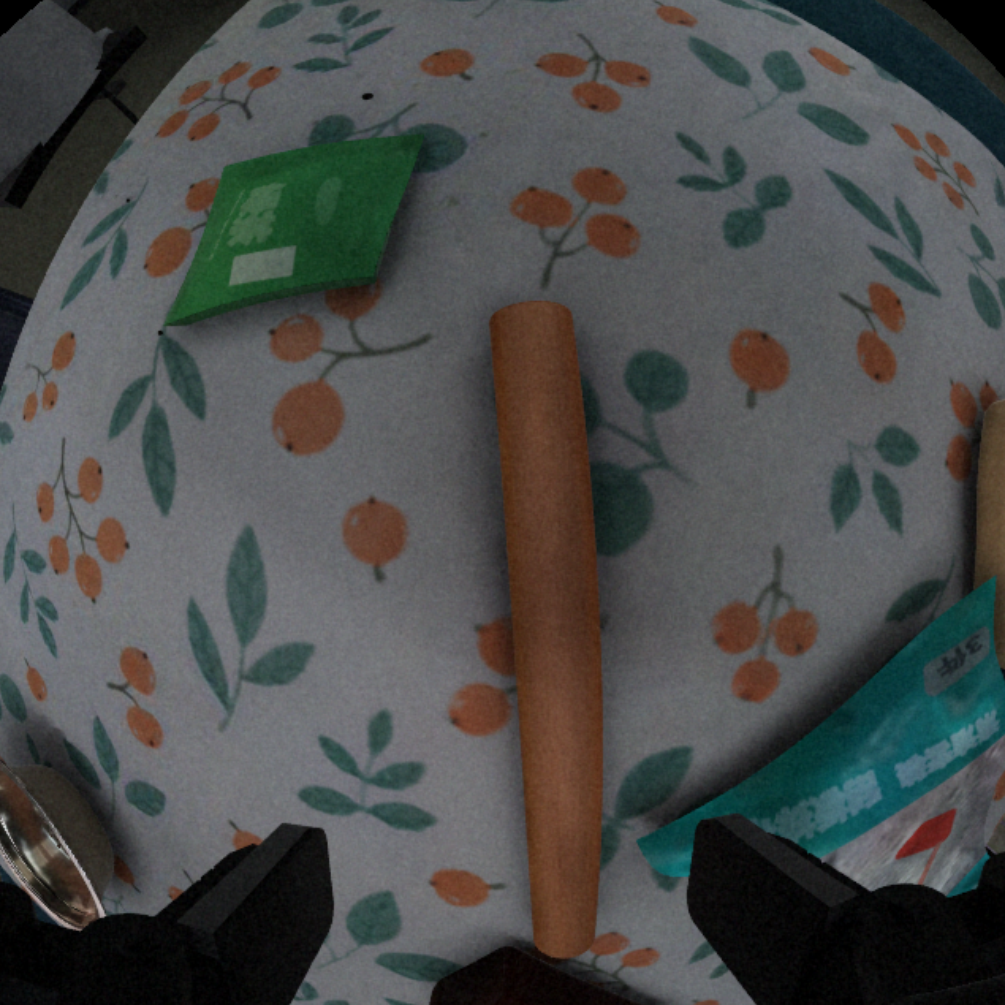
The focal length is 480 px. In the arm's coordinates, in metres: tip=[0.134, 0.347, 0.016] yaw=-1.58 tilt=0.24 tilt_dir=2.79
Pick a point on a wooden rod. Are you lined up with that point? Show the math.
Wooden rod: at (548, 720)
Going straight down, the gripper lands at: (520, 713)
Error right in the picture ≈ 0.009 m
Error up in the picture ≈ 0.001 m
Picture right, in the arm's axes = (cos(yaw), sin(yaw)) = (cos(-1.58), sin(-1.58)) = (-0.009, -1.000)
Picture up, in the arm's axes = (-sin(yaw), cos(yaw)) = (1.000, -0.009)
Move = error right × picture right + error up × picture up = 0.009 × (-0.009, -1.000) + 0.001 × (1.000, -0.009) = (0.001, -0.009) m
Goal = tip + move = (0.134, 0.347) + (0.001, -0.009) = (0.135, 0.338) m
Distance to move = √(0.001² + (-0.009)²) = 0.009 m
Lined up (within 0.02 m)? 0.009 < 0.02, so yes
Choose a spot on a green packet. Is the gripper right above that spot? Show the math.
Green packet: at (287, 239)
Going straight down, the gripper lands at: (520, 713)
Error right in the picture ≈ -0.087 m
Error up in the picture ≈ 0.166 m
Picture right, in the arm's axes = (cos(yaw), sin(yaw)) = (cos(-1.58), sin(-1.58)) = (-0.009, -1.000)
Picture up, in the arm's axes = (-sin(yaw), cos(yaw)) = (1.000, -0.009)
Move = error right × picture right + error up × picture up = -0.087 × (-0.009, -1.000) + 0.166 × (1.000, -0.009) = (0.167, 0.086) m
Goal = tip + move = (0.134, 0.347) + (0.167, 0.086) = (0.301, 0.433) m
Distance to move = √(0.167² + 0.086²) = 0.188 m
Lined up (within 0.02 m)? 0.188 ≥ 0.02, so no
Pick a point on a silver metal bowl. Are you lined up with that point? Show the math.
Silver metal bowl: at (60, 876)
Going straight down, the gripper lands at: (520, 713)
Error right in the picture ≈ -0.295 m
Error up in the picture ≈ -0.174 m
Picture right, in the arm's axes = (cos(yaw), sin(yaw)) = (cos(-1.58), sin(-1.58)) = (-0.009, -1.000)
Picture up, in the arm's axes = (-sin(yaw), cos(yaw)) = (1.000, -0.009)
Move = error right × picture right + error up × picture up = -0.295 × (-0.009, -1.000) + (-0.174) × (1.000, -0.009) = (-0.171, 0.297) m
Goal = tip + move = (0.134, 0.347) + (-0.171, 0.297) = (-0.037, 0.644) m
Distance to move = √((-0.171)² + 0.297²) = 0.343 m
Lined up (within 0.02 m)? 0.343 ≥ 0.02, so no
